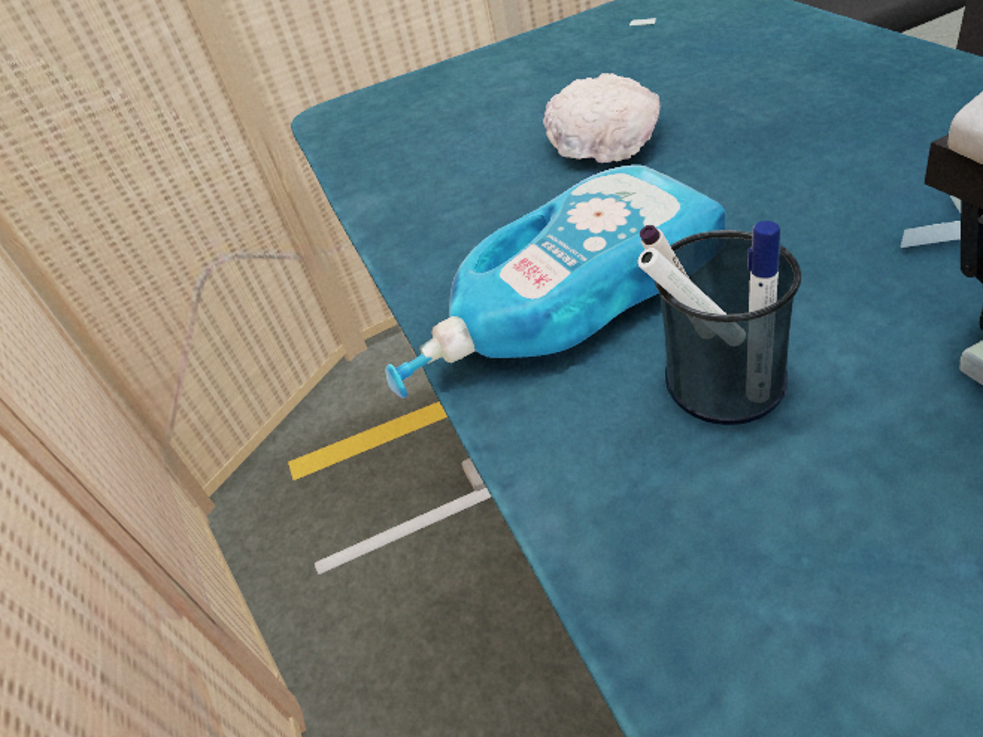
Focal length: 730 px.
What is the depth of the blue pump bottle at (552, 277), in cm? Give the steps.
Real size ~ 29.2 cm
Edge pixels: (386, 375), (699, 192)
Size in pixels = sqrt((699 - 386)**2 + (375 - 192)**2) = 363 px
Distance from the camera = focal length * real size / size in pixels = 730 * 29.2 / 363 = 58.7 cm
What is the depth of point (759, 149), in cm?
74.7
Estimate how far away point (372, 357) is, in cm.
173.4
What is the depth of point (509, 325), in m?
0.535
